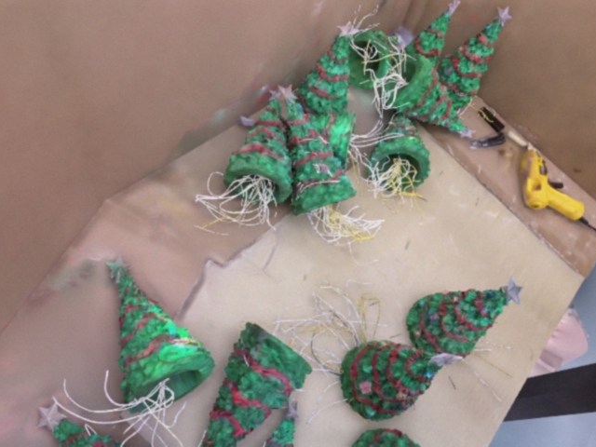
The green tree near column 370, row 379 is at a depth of 22.0 in.
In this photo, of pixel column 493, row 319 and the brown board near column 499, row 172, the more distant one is the brown board near column 499, row 172.
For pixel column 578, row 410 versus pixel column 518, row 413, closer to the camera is pixel column 578, row 410.
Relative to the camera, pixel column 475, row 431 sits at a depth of 24.6 in.
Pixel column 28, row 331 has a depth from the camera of 21.2 in.
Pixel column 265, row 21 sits 24.4 in from the camera.
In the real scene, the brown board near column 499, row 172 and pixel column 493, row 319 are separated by 15.1 in, point to point.
